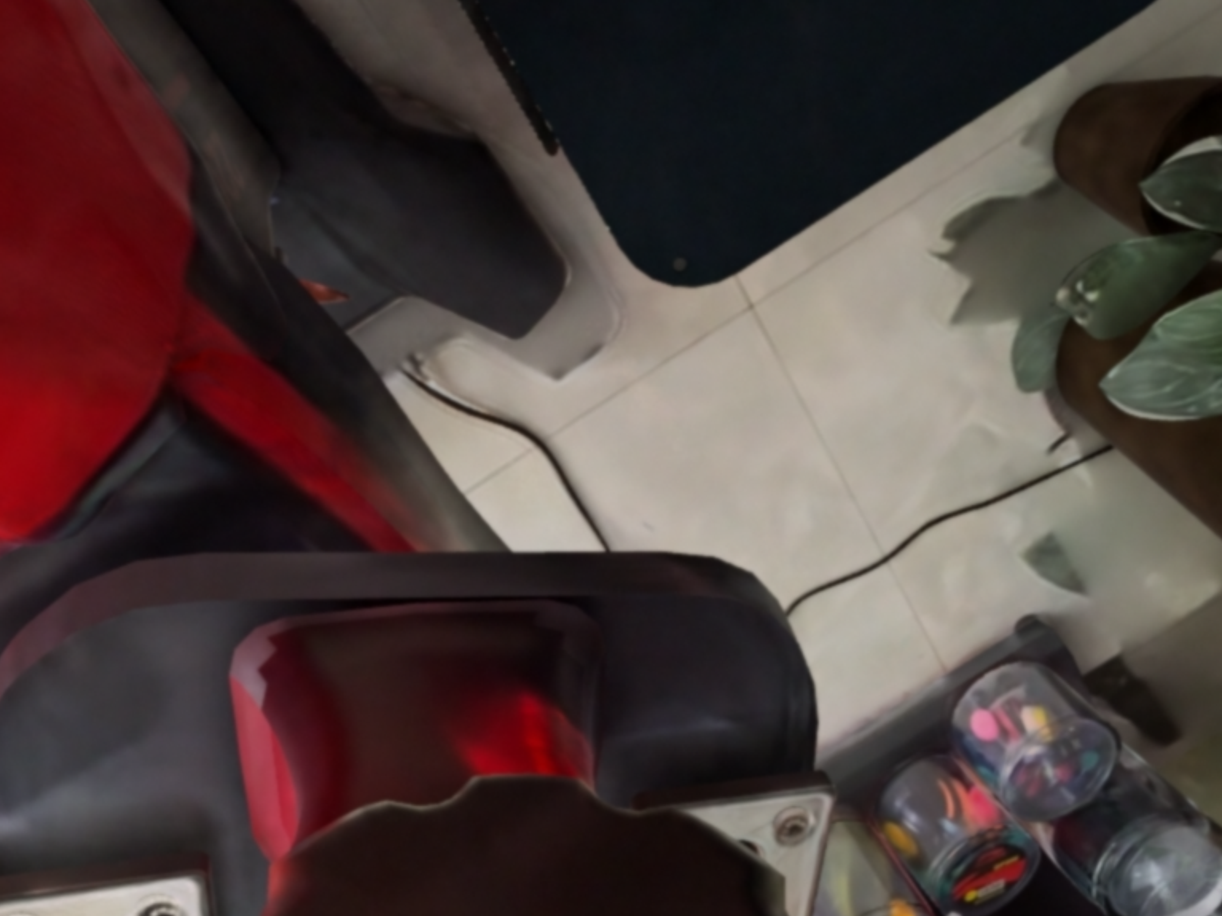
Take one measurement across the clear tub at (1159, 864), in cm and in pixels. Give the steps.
Actual span ≈ 17.4 cm
Opposite edges: (1080, 890), (1185, 795)
Span in the image = √((1185 − 1080)² + (890 − 795)²) = 142 px
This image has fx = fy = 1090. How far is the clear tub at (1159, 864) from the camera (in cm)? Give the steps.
Distance from the camera = focal length × actual span ÷ span in the image = 1090 × 17.4 ÷ 142 = 133.6 cm
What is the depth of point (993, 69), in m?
0.86
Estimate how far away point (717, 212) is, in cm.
86.8
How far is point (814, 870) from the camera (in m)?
0.27
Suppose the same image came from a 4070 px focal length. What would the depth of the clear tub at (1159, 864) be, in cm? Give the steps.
Distance from the camera = focal length × actual span ÷ span in the image = 4070 × 17.4 ÷ 142 = 498.7 cm
